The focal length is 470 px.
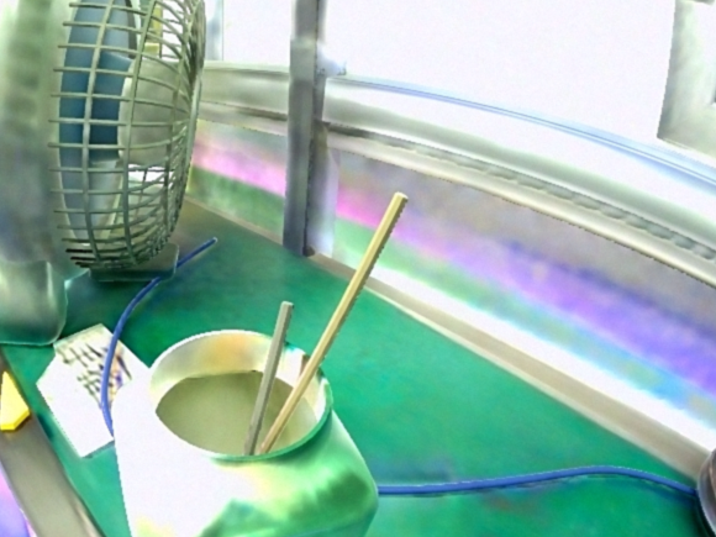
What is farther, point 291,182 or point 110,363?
point 291,182

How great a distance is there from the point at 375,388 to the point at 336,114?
19.9cm

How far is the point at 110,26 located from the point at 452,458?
0.27 metres

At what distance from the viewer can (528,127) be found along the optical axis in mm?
263

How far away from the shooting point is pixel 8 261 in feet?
0.68

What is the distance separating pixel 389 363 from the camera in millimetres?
280

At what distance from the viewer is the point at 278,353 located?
0.327ft

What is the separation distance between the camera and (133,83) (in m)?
0.19

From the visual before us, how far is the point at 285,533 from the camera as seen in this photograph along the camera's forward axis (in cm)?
7.7

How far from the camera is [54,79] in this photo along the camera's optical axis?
17.4cm

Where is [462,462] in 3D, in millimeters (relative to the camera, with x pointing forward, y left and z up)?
(218, -55, -94)

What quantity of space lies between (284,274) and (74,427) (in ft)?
0.66

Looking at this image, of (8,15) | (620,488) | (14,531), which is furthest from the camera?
(14,531)

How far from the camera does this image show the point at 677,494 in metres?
0.21

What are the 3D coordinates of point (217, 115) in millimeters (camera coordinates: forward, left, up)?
(423, 130, 149)
